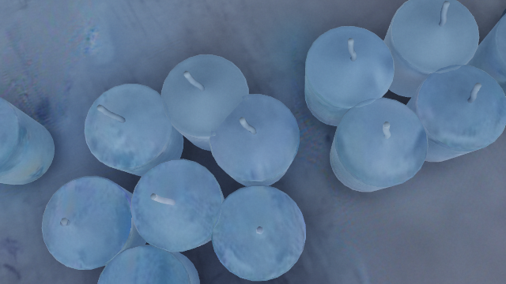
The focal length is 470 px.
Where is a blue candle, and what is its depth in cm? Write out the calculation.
Position in the image: (208, 95)
Endpoints: (177, 130), (227, 60)
Span in the image = sqrt((227 - 177)^2 + (130 - 60)^2) = 86 px
Physical span ≈ 3.8 cm
Depth = focal length * physical span / span in the image = 470 * 3.8 / 86 = 20.8 cm
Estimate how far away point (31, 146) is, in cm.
21.3
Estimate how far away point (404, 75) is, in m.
0.212
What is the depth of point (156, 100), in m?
0.201
